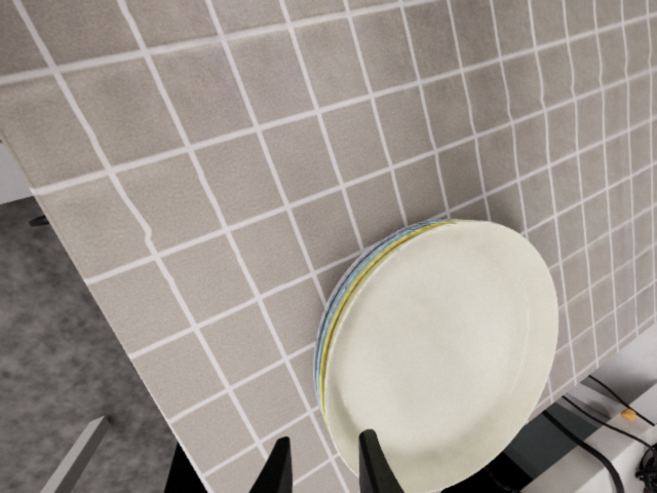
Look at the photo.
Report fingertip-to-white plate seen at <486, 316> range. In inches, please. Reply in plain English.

Roughly 5.9 inches.

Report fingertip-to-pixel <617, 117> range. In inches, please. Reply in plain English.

Roughly 14.9 inches.

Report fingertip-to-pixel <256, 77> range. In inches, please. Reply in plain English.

Roughly 7.5 inches.

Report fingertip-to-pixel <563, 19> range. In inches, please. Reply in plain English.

Roughly 13.8 inches.

